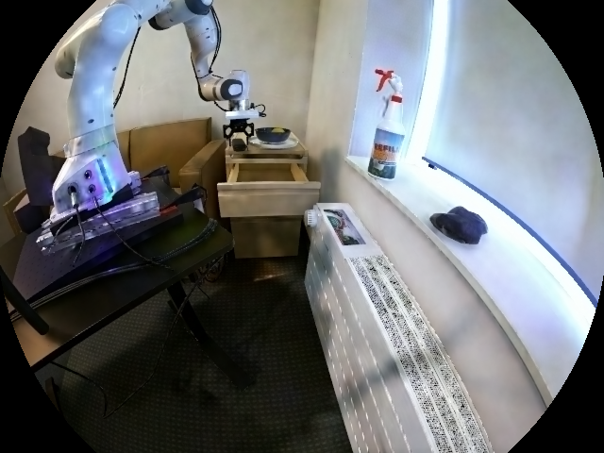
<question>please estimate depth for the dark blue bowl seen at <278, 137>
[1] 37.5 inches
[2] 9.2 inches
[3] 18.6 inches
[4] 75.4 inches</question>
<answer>1</answer>
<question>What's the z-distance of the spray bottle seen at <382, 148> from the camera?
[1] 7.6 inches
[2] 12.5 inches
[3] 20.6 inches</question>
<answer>3</answer>
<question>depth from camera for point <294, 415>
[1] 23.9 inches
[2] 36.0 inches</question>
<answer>1</answer>
